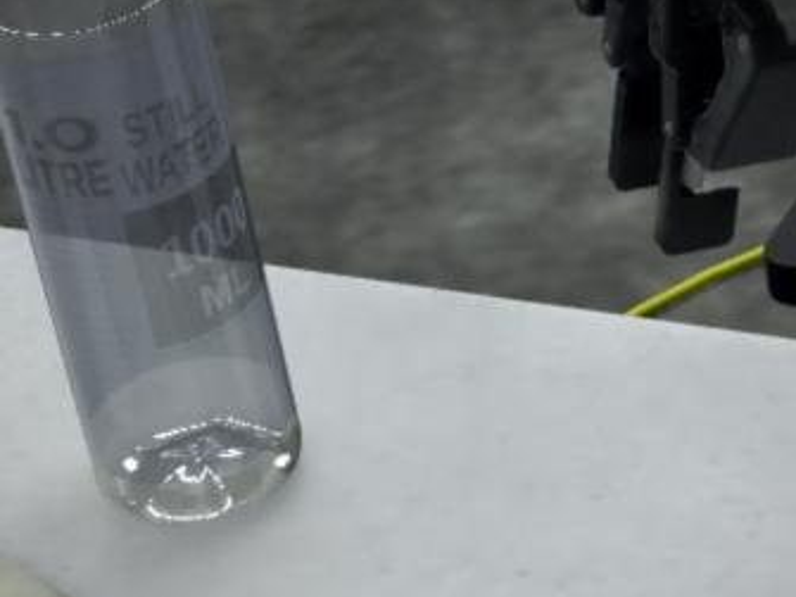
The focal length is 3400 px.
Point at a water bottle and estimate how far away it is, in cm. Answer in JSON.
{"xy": [169, 384], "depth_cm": 112.0}
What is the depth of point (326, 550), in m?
1.141
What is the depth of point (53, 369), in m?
1.254
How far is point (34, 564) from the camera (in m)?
1.156
